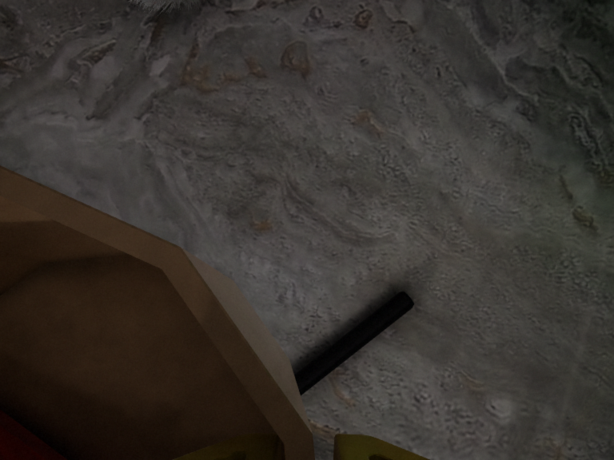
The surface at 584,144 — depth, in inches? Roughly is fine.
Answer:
10 in
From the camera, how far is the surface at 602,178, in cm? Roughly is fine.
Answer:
25 cm
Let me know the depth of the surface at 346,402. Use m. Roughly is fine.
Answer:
0.24 m
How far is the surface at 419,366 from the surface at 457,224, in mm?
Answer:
60 mm
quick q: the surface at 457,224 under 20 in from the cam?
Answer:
Yep
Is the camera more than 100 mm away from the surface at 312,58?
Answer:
Yep
